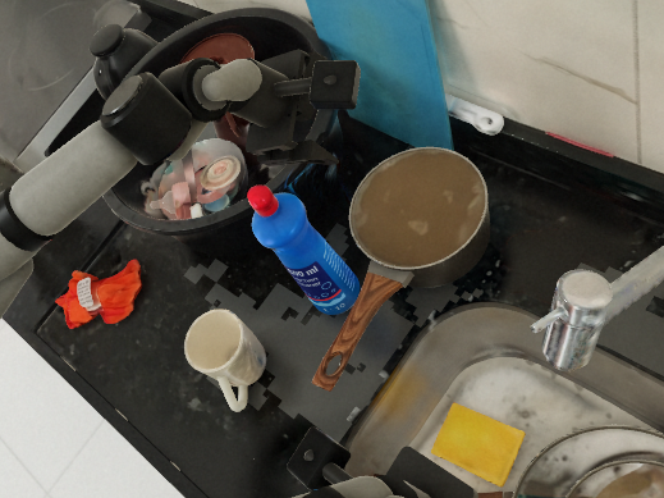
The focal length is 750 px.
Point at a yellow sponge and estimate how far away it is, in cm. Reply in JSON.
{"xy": [479, 434], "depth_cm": 101.6}
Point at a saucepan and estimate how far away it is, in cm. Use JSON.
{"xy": [420, 193], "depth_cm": 94.4}
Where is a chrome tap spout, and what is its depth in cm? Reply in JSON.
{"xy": [576, 337], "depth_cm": 50.2}
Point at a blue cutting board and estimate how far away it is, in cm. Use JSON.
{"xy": [389, 14], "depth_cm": 88.9}
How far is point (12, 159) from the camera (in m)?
1.353
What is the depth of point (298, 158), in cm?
76.8
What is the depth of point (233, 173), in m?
1.154
